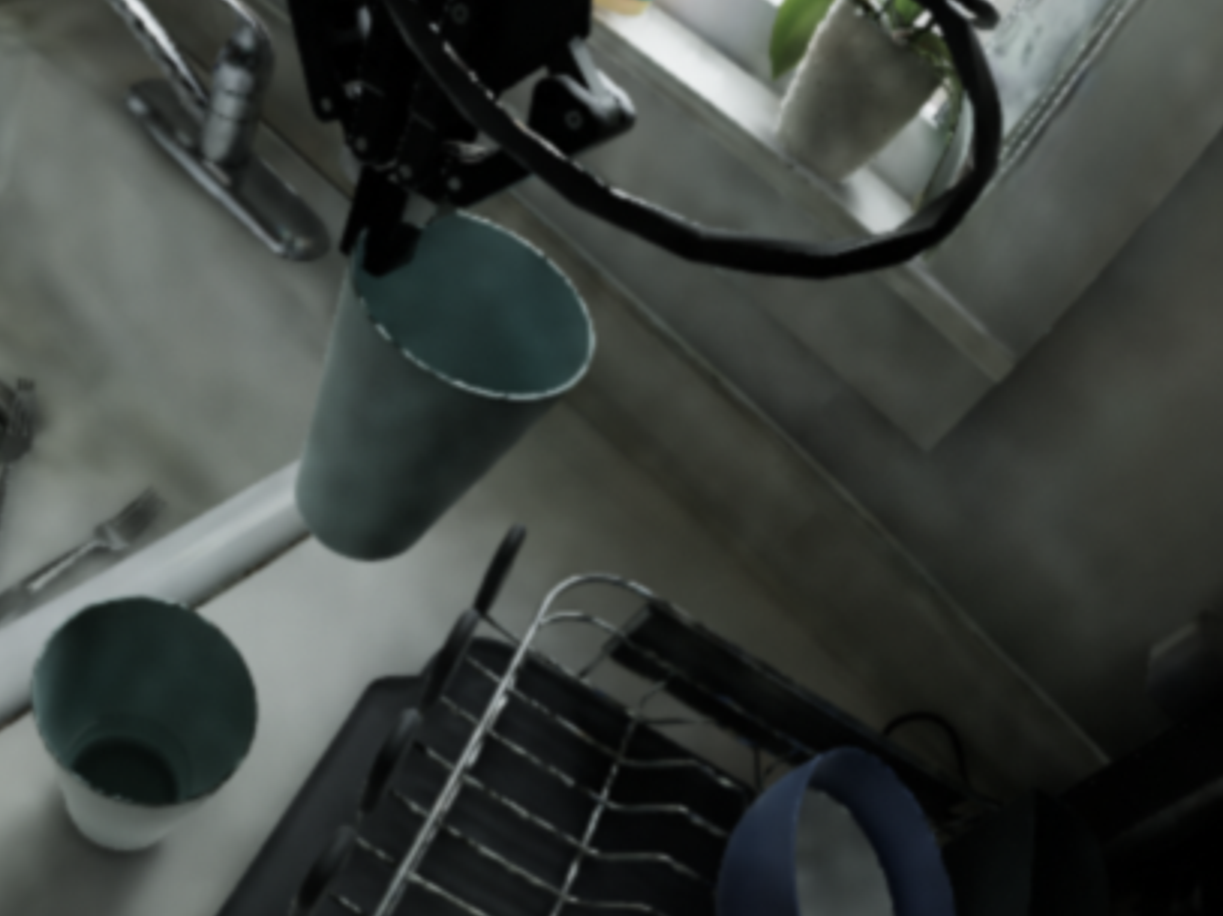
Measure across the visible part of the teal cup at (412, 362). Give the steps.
Actual span ≈ 13.0 cm
Opposite edges: (294, 481), (530, 246)
Apparent span = √((530 - 294)² + (481 - 246)²) = 333 px
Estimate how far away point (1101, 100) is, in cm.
45.2
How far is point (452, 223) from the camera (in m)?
0.345
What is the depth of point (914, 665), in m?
0.660
